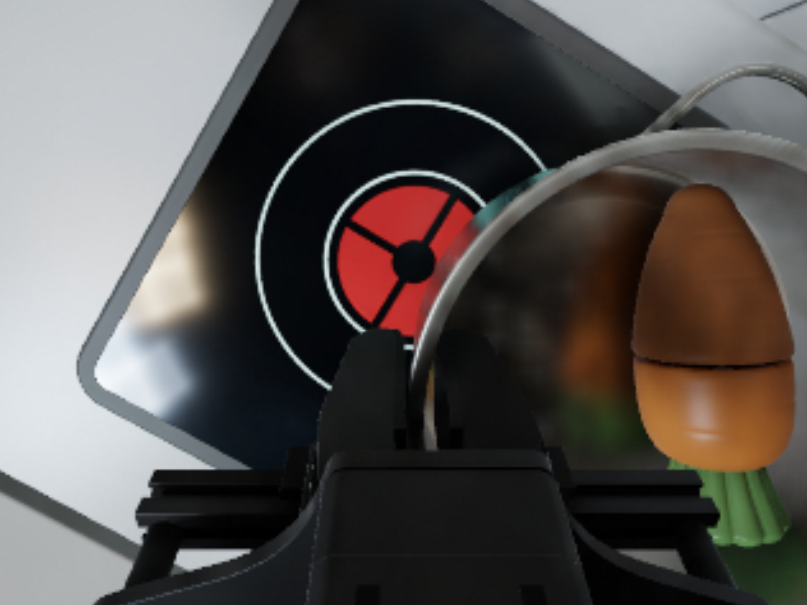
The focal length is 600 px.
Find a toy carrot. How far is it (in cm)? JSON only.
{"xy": [734, 289], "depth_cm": 14.3}
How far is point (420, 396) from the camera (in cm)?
12.5
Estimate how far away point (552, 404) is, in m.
0.180
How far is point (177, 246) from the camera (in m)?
0.203
